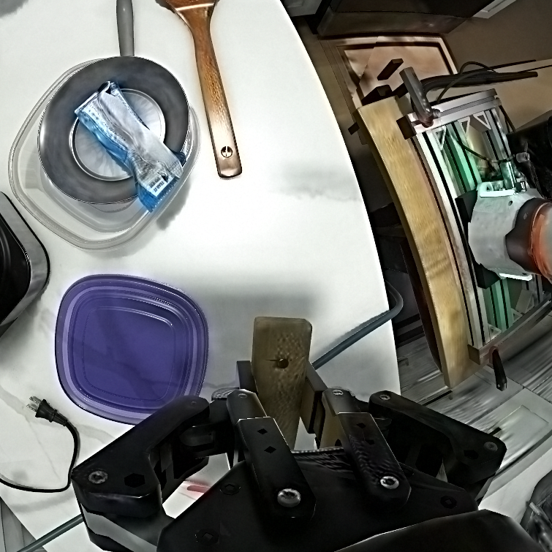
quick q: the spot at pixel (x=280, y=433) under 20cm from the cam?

yes

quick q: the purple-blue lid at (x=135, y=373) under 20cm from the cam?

no

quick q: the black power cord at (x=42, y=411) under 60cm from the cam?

yes

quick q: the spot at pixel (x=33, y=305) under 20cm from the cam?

no

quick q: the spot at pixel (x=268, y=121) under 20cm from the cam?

no

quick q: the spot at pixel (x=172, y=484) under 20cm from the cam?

yes

